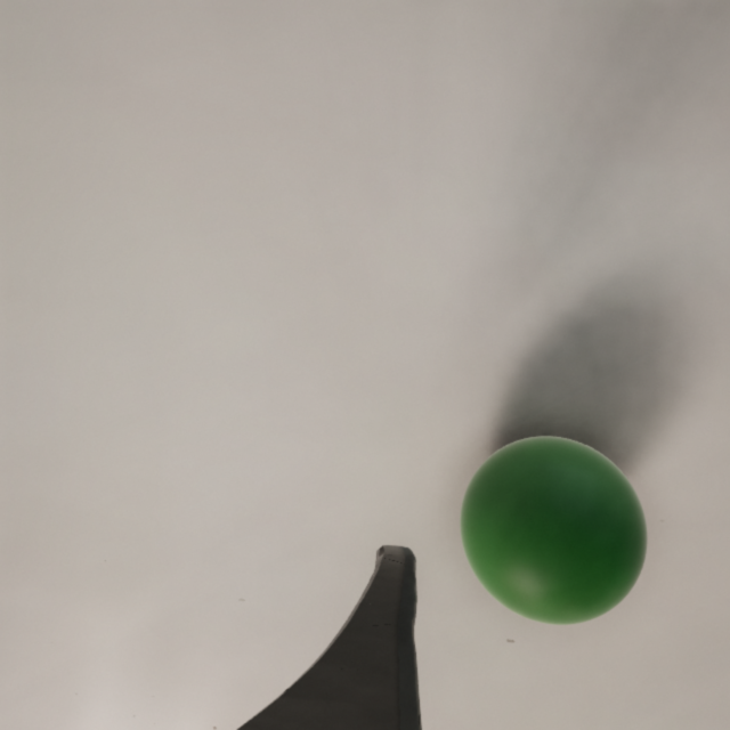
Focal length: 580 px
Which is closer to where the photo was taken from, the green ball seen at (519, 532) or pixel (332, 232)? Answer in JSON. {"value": "green ball seen at (519, 532)"}
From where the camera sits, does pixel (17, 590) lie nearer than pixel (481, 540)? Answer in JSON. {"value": false}
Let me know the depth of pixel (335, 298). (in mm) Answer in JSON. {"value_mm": 158}
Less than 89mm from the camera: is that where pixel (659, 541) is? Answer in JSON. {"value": false}
